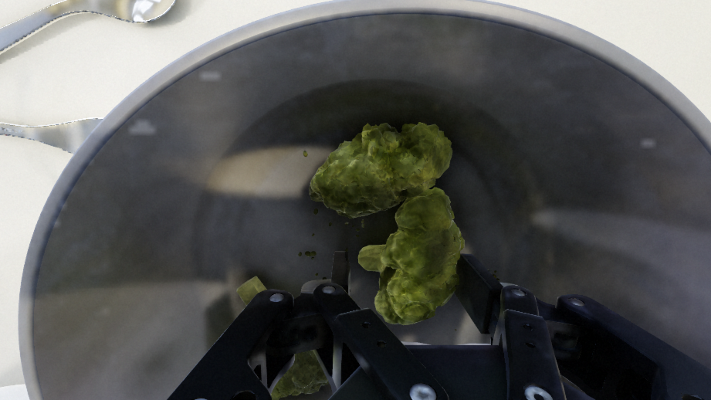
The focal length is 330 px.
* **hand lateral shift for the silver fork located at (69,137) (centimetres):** left by 18.2
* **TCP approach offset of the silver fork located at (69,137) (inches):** 1.4
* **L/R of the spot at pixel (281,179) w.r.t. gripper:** left
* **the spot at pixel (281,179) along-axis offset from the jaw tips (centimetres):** 1.9
